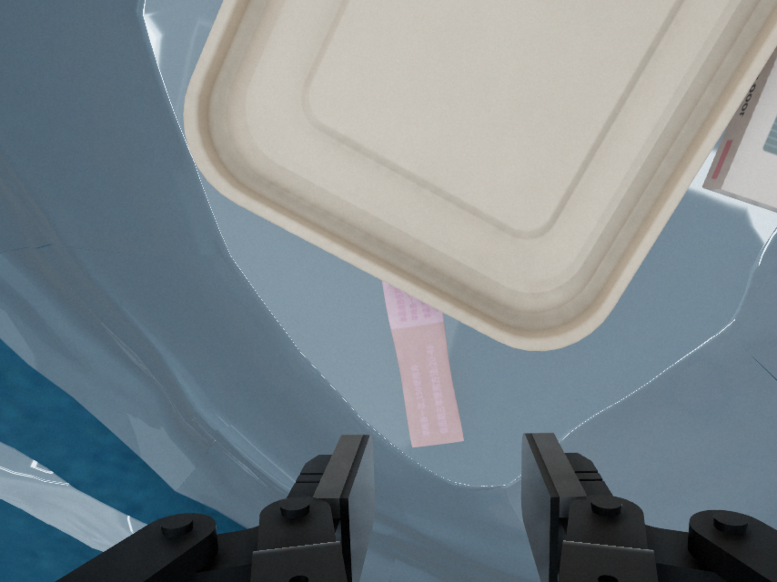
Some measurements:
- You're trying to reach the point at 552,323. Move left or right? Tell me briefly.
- Pretty sure it's right.
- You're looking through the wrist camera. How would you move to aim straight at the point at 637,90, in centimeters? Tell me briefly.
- Correction is 4.6 cm to the right and 8.9 cm up.
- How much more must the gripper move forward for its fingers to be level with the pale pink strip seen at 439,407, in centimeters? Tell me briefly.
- 7.5 cm along the approach axis.
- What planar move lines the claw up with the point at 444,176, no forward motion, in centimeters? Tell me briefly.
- Translate 0.1 cm to the left and 6.8 cm up.
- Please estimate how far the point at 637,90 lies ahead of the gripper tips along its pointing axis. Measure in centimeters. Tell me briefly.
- The point at 637,90 is 3.2 cm ahead.
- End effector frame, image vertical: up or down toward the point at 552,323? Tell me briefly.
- Go up.
